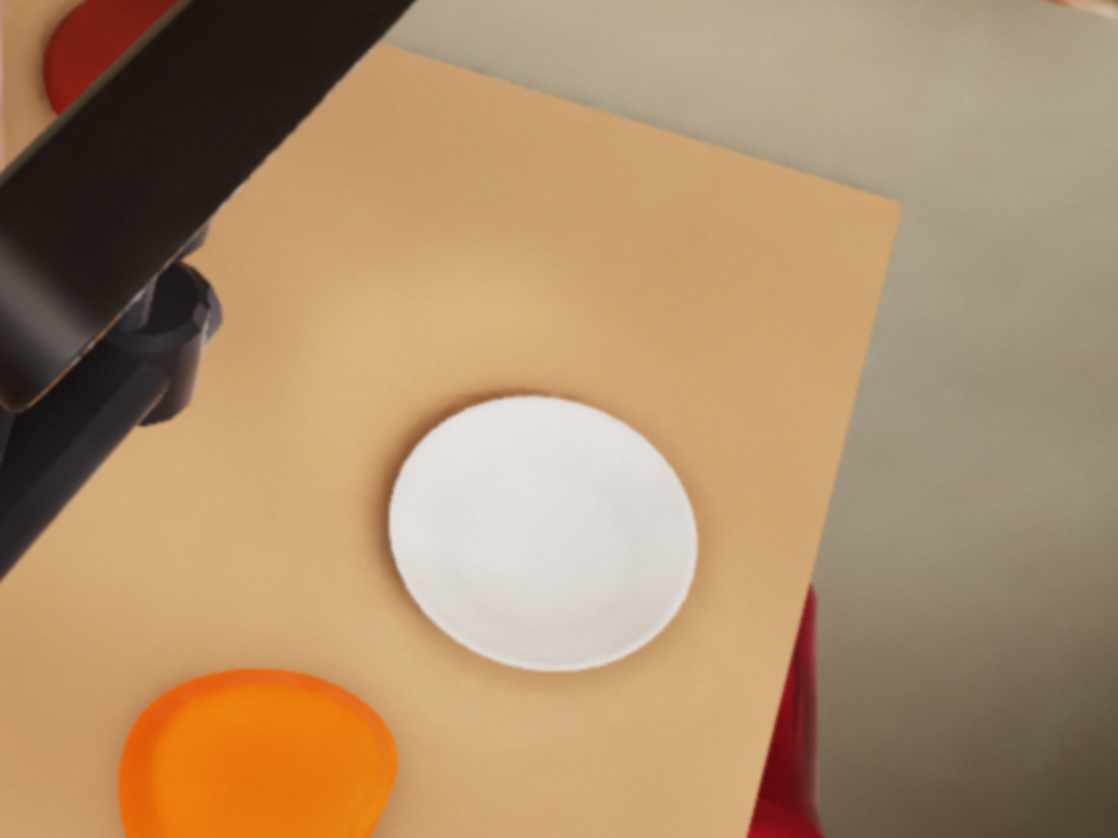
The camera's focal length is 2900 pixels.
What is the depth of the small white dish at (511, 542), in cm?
89.1
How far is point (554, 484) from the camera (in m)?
0.897
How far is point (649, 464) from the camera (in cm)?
89.4
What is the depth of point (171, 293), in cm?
63.7
